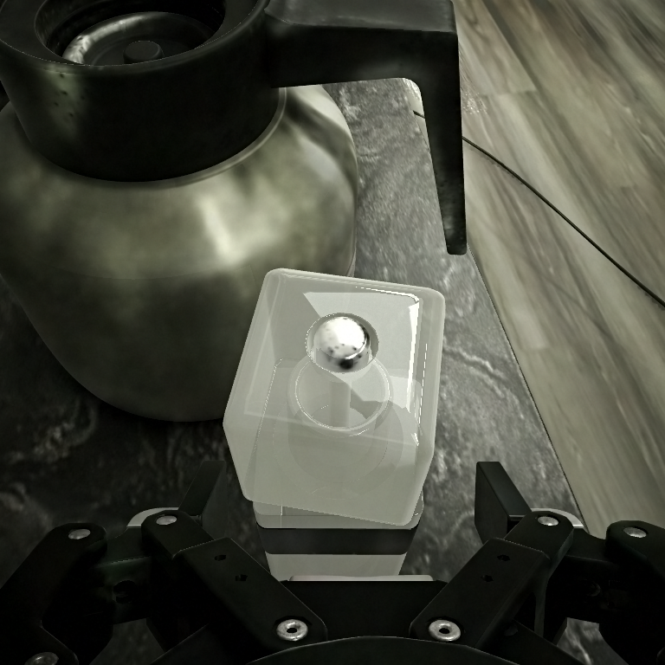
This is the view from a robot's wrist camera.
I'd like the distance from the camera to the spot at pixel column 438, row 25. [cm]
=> ~21.0 cm
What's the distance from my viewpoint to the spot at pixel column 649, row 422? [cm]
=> ~126.8 cm
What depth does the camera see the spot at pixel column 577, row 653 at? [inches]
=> ~9.7 in
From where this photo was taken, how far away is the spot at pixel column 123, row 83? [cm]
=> ~18.7 cm
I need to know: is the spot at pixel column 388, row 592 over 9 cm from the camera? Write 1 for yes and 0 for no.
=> 1
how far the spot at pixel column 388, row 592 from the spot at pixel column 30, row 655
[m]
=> ~0.065 m
